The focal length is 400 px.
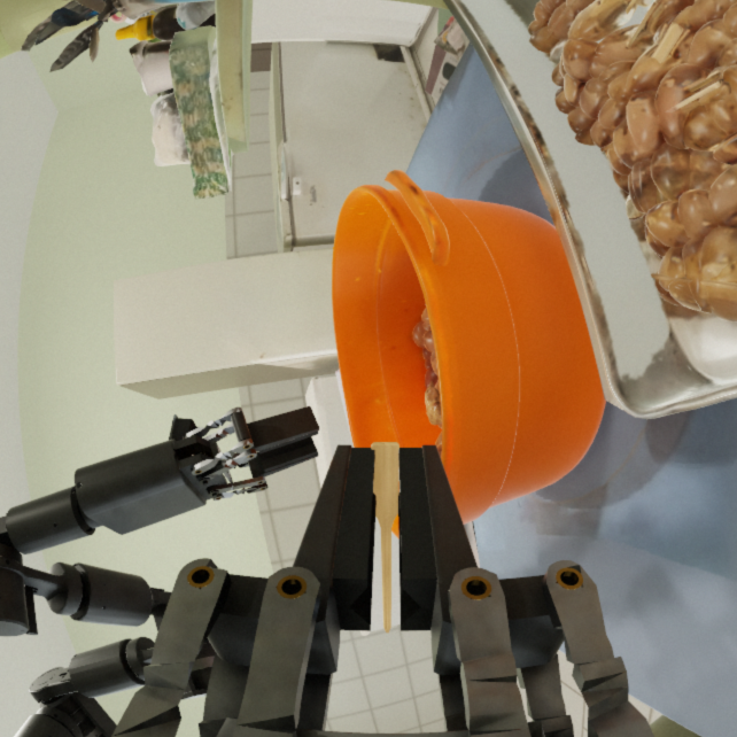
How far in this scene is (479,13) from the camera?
24.3cm

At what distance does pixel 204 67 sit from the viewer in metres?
0.291

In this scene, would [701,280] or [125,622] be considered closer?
[701,280]

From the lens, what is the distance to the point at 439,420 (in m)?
0.391

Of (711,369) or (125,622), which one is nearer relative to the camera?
(711,369)

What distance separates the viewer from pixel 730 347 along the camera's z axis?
15.4 cm

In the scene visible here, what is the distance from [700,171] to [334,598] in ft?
0.783

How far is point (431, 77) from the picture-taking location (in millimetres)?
612

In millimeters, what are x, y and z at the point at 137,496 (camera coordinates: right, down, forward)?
(-183, 96, 270)

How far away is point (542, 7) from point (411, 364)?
0.410 metres

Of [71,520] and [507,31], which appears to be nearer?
[507,31]

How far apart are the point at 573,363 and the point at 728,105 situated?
17.8cm

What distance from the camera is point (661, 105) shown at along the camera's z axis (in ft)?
0.446

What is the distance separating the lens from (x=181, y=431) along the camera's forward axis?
33.2cm

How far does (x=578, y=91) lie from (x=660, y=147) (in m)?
0.075

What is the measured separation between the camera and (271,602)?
6.5 centimetres

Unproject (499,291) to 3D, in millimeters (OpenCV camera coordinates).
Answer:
(73, -44, 214)
